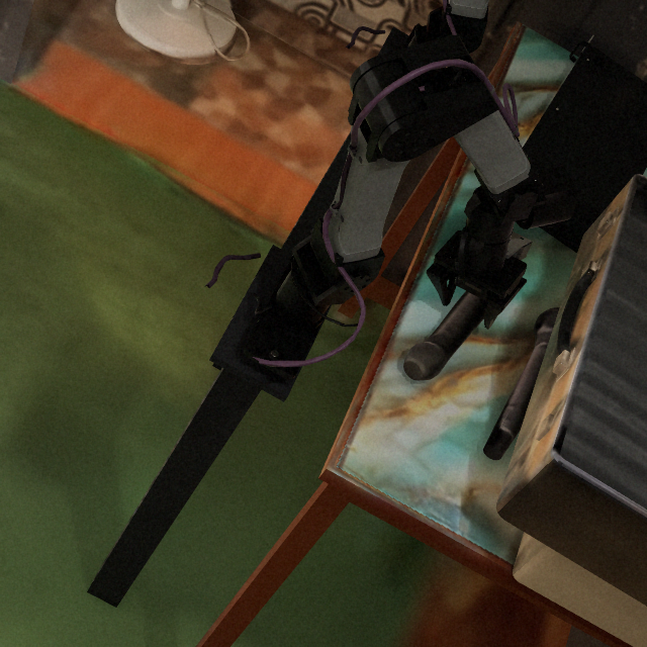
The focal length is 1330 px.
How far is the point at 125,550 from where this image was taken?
82.45 inches

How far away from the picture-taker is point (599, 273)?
1.623 m

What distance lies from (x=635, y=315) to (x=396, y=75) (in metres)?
0.505

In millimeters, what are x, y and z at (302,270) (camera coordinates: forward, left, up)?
(1580, 25, 63)

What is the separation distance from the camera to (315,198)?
2.216 meters

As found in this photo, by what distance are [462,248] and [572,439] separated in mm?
270

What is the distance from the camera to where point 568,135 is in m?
2.038

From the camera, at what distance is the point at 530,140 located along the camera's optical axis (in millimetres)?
1994

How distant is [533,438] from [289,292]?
0.334 metres

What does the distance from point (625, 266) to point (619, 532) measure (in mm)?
406

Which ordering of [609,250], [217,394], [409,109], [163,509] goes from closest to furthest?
[409,109], [609,250], [217,394], [163,509]

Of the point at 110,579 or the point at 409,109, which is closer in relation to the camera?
the point at 409,109

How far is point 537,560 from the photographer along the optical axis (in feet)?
5.007

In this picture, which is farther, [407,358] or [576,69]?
[576,69]

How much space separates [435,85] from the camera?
1.379 metres

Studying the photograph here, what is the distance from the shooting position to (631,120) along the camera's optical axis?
2127 millimetres

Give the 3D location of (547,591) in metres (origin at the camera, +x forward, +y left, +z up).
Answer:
(1.557, -0.261, -0.313)
